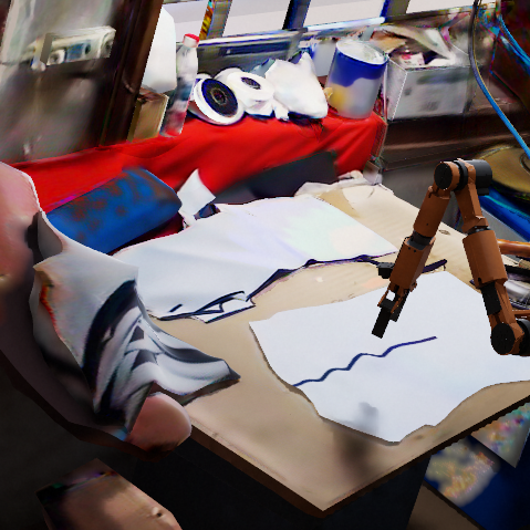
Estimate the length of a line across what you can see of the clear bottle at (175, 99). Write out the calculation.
True span ≈ 19.4 cm
Endpoints: (165, 136), (190, 47)
Apparent span = √((190 - 165)² + (136 - 47)²) = 92 px
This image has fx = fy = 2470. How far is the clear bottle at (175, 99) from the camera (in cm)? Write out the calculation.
Depth = focal length × true span / apparent span = 2470 × 19.4 / 92 = 520.8 cm
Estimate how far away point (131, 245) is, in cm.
482.4
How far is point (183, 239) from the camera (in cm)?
488.9
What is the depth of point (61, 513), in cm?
416.6
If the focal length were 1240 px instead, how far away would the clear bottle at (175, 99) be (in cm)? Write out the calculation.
Depth = focal length × true span / apparent span = 1240 × 19.4 / 92 = 261.5 cm
